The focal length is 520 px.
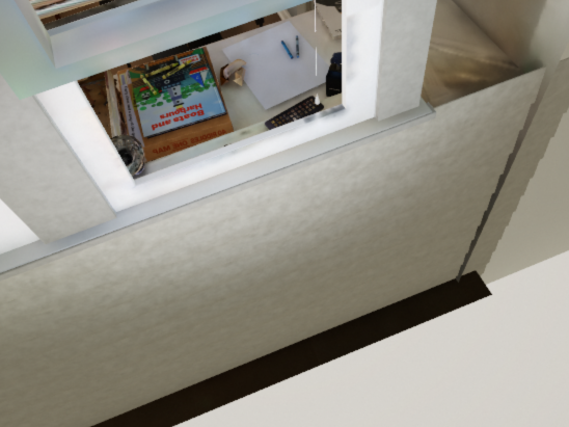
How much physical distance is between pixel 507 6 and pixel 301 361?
1.419 metres

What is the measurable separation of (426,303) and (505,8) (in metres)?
1.222

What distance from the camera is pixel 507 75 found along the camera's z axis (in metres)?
1.291

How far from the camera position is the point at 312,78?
1339 mm

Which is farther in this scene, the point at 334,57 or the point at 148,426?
the point at 148,426

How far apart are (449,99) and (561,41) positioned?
0.852 ft

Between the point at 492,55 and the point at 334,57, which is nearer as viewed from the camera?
the point at 334,57

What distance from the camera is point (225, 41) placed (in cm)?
145.5

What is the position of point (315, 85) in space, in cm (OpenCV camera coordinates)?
(7.8, -33.0, 132.0)

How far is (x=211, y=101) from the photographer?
1241 mm

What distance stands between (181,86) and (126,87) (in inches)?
6.03

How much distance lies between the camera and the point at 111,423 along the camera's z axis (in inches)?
78.24

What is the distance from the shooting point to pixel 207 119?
1.220 meters

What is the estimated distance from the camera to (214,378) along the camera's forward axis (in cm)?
204.1

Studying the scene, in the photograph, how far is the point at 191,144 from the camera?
1.238 m

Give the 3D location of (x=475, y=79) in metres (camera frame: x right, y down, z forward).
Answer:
(0.474, -0.335, 1.292)

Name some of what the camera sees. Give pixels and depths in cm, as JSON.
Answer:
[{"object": "book", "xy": [191, 88], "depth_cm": 127.1}]
